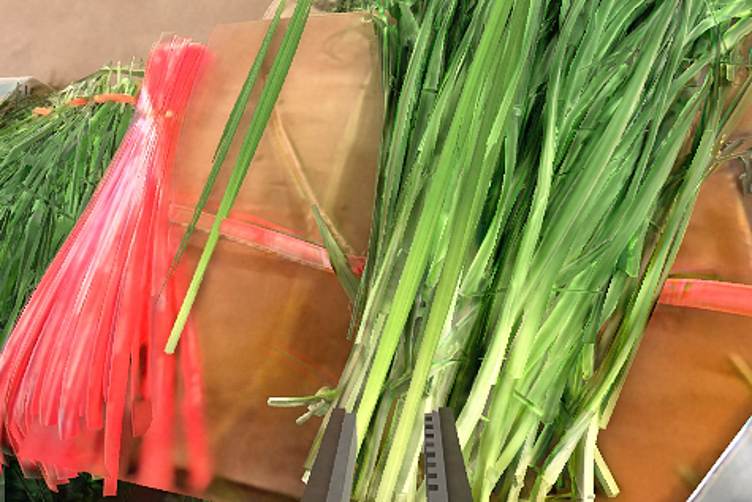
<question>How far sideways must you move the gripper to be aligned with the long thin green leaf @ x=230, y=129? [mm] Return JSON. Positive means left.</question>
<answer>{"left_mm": 136}</answer>
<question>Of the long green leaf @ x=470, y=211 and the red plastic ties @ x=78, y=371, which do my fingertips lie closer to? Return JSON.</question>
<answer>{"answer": "long green leaf"}</answer>
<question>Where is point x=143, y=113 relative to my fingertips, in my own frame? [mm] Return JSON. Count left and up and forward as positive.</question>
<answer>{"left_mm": 209, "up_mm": 88, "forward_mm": 324}</answer>
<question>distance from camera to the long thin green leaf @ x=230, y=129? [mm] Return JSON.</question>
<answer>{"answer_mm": 442}</answer>
